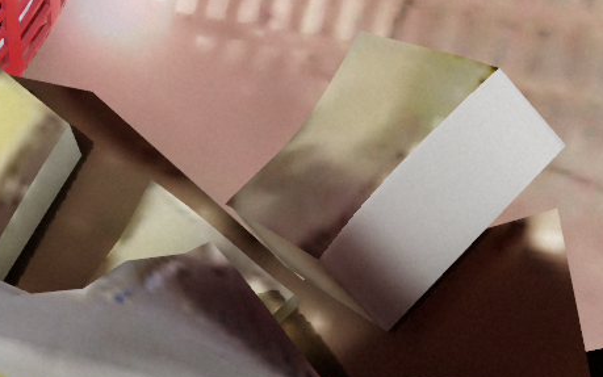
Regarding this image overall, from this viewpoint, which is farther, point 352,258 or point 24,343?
point 352,258

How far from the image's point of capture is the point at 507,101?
1.911ft

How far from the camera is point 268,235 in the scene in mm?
572

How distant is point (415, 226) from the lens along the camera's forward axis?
0.58 m

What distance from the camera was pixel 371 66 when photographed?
58.2 cm

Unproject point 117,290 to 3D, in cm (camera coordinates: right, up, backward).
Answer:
(-3.8, -2.1, -53.9)

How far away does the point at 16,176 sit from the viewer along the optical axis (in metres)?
0.58

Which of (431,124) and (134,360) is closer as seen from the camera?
(134,360)

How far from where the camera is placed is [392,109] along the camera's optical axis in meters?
0.58

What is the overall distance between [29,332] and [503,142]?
121 mm

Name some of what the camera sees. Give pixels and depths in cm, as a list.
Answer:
- large red basket [11, 55]: 96.7 cm

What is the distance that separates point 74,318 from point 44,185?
59mm

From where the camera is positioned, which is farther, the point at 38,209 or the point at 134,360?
the point at 38,209

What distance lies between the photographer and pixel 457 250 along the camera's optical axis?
583mm

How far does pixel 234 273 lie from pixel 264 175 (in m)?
0.03

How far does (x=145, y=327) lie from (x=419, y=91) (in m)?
0.09

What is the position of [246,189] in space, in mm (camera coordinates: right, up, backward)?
(-12, 0, -573)

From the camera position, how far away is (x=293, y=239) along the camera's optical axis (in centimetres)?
56.7
